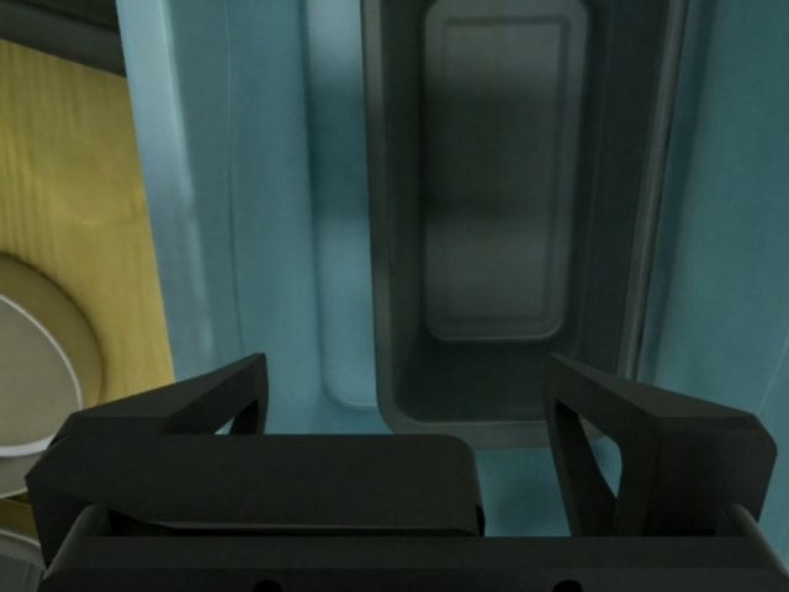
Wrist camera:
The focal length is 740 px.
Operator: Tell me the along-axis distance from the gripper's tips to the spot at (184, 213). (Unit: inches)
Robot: 1.2 inches
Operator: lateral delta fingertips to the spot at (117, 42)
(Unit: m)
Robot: 0.119 metres to the left
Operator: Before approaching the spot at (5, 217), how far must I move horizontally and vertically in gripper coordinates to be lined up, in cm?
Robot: 21.6 centimetres to the left, then 2.9 centimetres down
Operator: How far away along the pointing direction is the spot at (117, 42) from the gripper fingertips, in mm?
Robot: 152 millimetres
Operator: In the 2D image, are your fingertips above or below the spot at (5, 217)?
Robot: below
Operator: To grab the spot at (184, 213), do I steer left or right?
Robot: left
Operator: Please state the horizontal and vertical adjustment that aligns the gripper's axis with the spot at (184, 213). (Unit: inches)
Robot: 2.5 inches to the left, then 1.4 inches up
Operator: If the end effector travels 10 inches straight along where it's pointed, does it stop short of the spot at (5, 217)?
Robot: no
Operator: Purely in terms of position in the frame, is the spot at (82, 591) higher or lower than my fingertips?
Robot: lower
